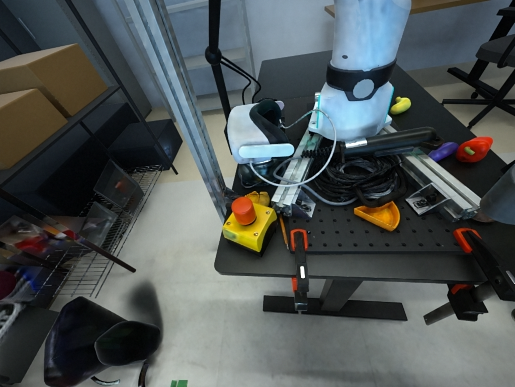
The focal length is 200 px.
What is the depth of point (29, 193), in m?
1.190
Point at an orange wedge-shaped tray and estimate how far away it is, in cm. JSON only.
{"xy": [389, 221], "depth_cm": 35.8}
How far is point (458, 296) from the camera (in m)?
0.321
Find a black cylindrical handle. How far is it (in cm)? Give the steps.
Location: (425, 140)
Edge pixels: (385, 134), (388, 155)
Span in pixels = √((388 - 385)² + (155 - 134)²) = 21 px
Actual span ≈ 4.4 cm
Distance from the camera = focal length · actual span / span in pixels = 200 · 4.4 / 21 = 41.9 cm
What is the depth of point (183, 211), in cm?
142.6
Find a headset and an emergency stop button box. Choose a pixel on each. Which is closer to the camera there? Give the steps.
Headset: at (255, 139), depth ≈ 39.7 cm
Emergency stop button box: at (251, 222), depth ≈ 34.7 cm
Compare the depths: 34.7 < 39.7
Closer: emergency stop button box
